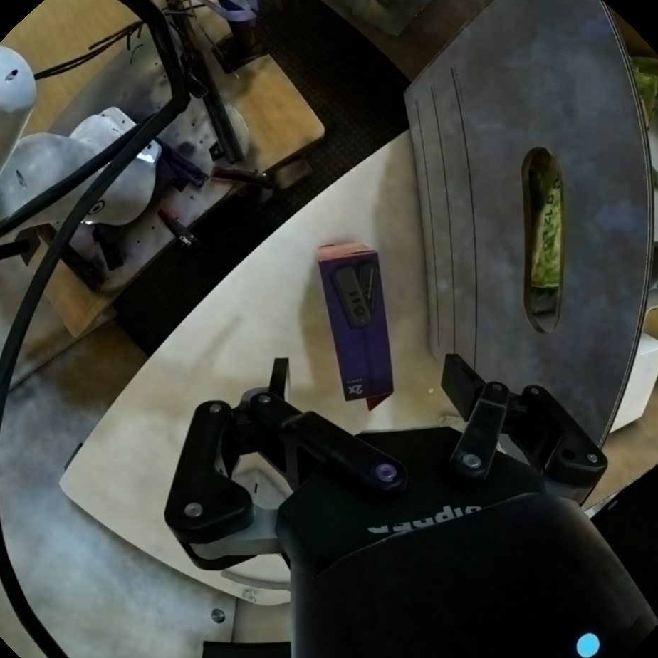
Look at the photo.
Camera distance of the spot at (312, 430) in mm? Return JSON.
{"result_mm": 88}

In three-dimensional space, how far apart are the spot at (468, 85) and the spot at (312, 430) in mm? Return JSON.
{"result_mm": 227}

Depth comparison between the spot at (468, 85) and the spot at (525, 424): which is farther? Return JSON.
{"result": "spot at (468, 85)"}

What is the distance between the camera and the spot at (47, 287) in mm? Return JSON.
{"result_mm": 474}

